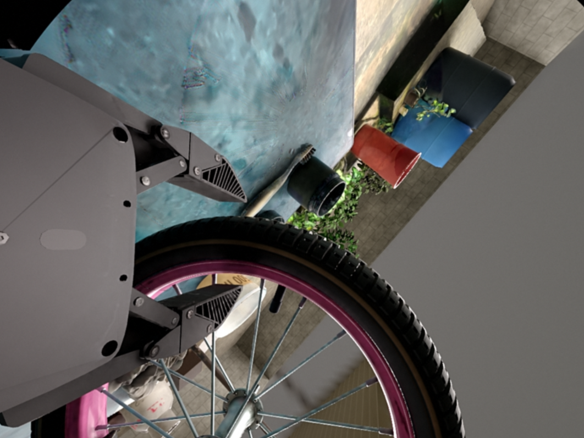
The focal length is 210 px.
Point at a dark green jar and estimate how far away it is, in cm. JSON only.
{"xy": [320, 191], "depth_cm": 35.1}
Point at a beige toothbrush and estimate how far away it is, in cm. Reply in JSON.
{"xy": [251, 206], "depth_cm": 32.3}
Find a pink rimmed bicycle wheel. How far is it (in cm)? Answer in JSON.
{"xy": [359, 306], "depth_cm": 15.6}
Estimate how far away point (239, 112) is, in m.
0.210
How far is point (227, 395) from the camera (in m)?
0.217
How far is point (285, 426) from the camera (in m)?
0.166
